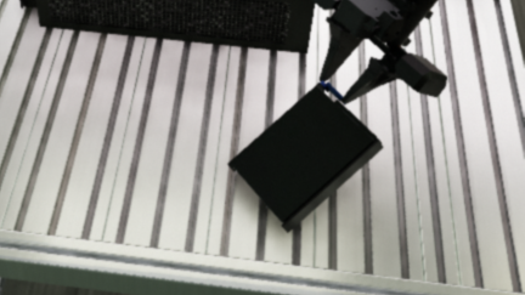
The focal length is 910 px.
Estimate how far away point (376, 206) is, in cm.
107.8
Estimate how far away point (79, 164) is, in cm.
113.2
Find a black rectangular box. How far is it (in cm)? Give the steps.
Position in the image: (303, 154)
Opposite edges: (259, 196), (352, 114)
Size in pixels = √((352 − 259)² + (196 − 114)²) = 124 px
Actual size ≈ 14.5 cm
Distance = focal length × actual size / size in pixels = 910 × 14.5 / 124 = 106.4 cm
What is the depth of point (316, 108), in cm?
108.8
